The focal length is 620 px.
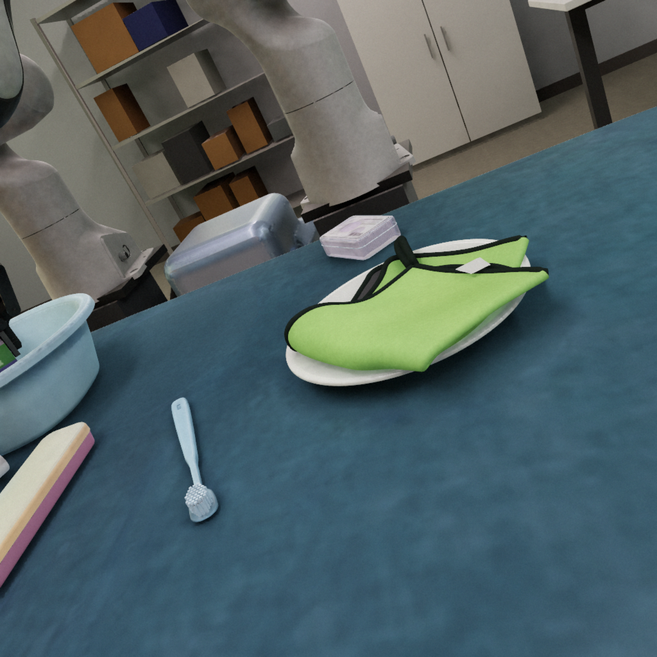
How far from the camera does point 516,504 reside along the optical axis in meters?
0.298

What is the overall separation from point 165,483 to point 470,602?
0.865 feet

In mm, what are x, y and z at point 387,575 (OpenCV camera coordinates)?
(28, 118, 295)

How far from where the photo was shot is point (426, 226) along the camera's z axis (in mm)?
681

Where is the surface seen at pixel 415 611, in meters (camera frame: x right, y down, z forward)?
(0.038, 0.124, 0.272)

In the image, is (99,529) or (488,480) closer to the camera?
(488,480)

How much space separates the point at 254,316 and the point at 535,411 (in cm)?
38.5

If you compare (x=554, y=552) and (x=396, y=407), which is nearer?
(x=554, y=552)

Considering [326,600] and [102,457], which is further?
[102,457]

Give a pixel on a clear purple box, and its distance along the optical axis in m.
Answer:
(346, 237), 0.684 m

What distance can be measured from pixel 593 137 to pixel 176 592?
629 millimetres

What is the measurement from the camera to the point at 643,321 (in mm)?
376

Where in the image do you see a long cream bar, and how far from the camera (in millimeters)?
[8, 564], 439 millimeters

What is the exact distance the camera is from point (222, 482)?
42.4 centimetres

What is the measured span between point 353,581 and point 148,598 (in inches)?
5.16

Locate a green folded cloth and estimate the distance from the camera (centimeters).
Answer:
(400, 332), 40.5 centimeters

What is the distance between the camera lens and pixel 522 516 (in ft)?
0.954

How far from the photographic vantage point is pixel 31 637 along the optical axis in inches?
14.61

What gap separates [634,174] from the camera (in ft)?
1.846

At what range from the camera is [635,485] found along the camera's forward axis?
278 mm

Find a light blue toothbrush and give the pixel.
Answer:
(201, 504)
